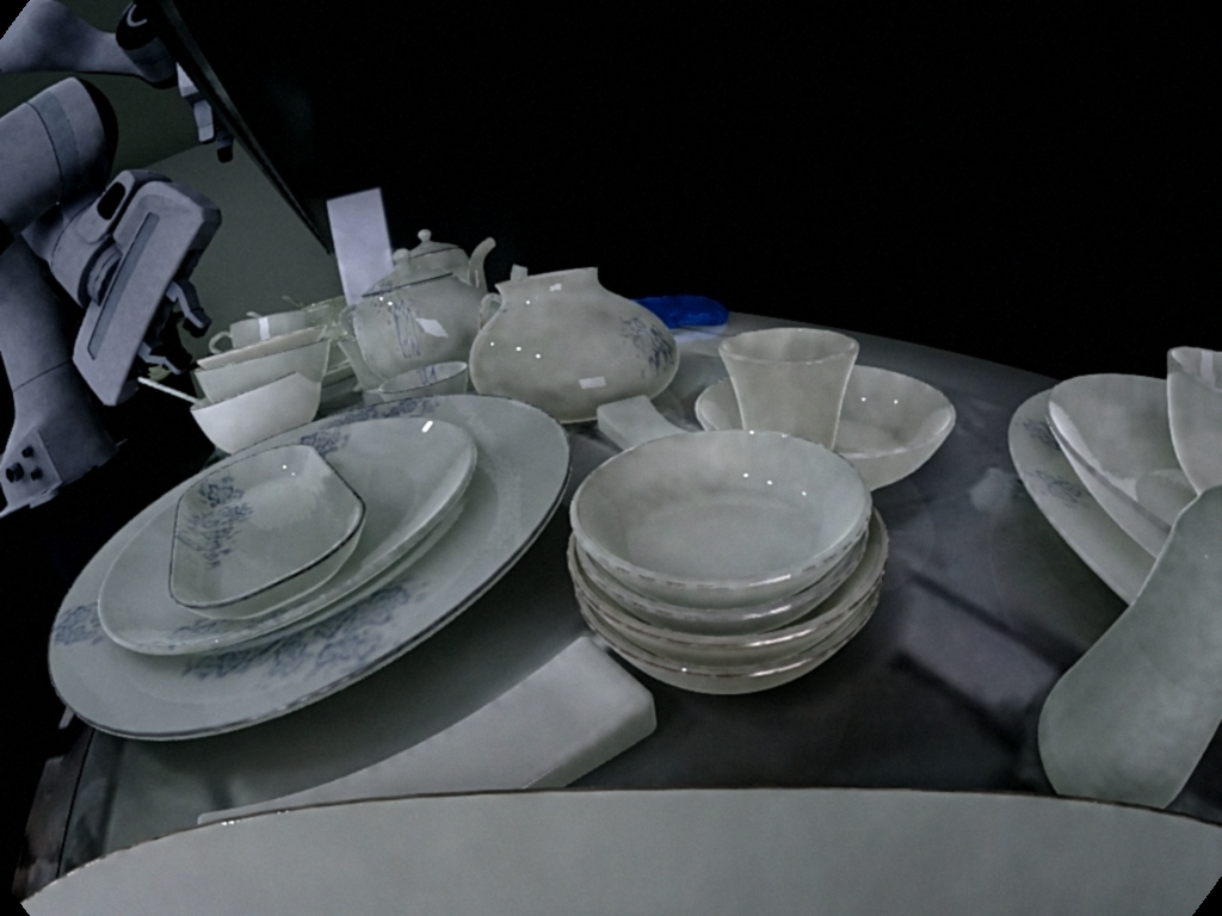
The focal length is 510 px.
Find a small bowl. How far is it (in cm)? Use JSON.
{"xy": [707, 527], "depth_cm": 13.1}
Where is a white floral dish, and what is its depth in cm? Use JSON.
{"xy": [267, 511], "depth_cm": 20.6}
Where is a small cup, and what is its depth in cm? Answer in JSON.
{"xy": [767, 372], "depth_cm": 18.0}
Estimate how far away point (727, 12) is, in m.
0.362
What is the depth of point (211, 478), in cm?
22.5
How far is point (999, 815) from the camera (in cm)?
4.4
